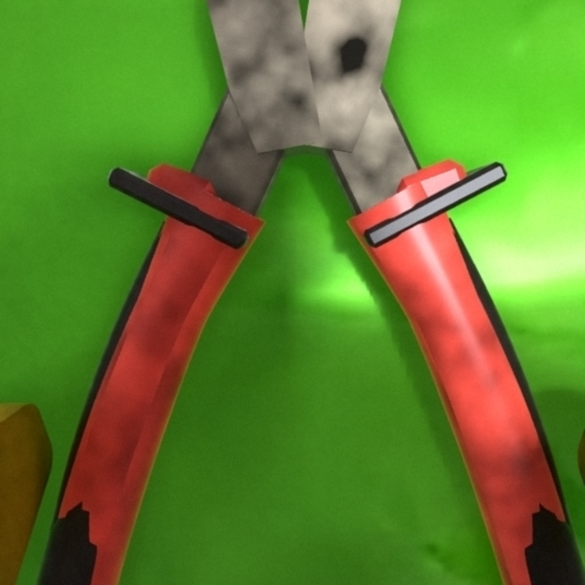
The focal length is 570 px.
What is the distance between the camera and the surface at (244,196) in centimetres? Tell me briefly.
Close to 8.8 cm.
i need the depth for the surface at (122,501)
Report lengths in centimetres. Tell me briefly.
9.4 cm, roughly.
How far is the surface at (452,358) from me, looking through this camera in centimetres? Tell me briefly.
Estimated at 8.8 cm.
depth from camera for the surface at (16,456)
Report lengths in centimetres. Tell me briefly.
Close to 8.9 cm.
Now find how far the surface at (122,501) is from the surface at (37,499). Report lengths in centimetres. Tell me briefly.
roughly 1.5 cm
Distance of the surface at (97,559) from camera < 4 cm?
No
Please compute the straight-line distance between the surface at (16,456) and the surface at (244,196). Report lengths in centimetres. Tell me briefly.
Best guess: 5.4 cm.
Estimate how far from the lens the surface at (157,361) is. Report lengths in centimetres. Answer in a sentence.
The camera is 9.0 cm from the surface at (157,361).
